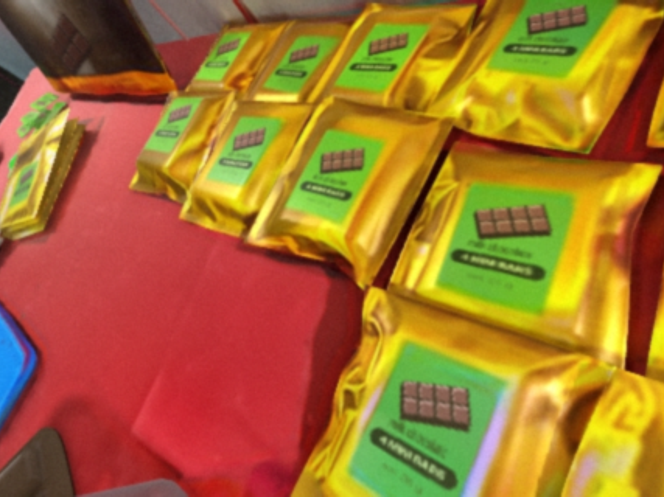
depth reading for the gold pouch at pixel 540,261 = 10.3 cm
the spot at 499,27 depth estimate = 14.6 cm
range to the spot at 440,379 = 10.1 cm
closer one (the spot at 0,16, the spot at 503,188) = the spot at 503,188
